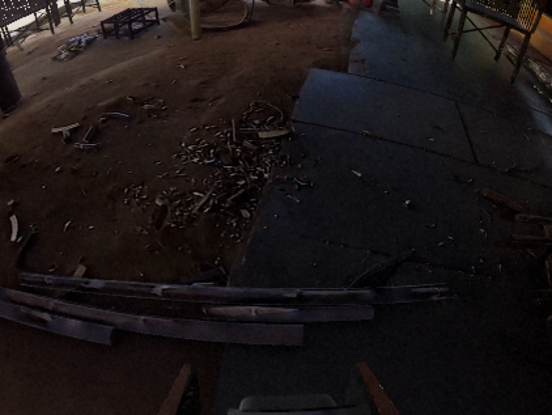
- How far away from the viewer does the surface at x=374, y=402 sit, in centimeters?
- 11 centimeters.
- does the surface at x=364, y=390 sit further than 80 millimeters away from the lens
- Yes.
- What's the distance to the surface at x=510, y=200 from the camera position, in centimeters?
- It's about 83 centimeters away.
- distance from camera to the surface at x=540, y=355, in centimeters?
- The surface at x=540, y=355 sits about 51 centimeters away.
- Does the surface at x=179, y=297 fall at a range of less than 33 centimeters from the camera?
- No.
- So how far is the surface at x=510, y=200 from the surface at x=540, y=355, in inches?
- The distance is about 20 inches.
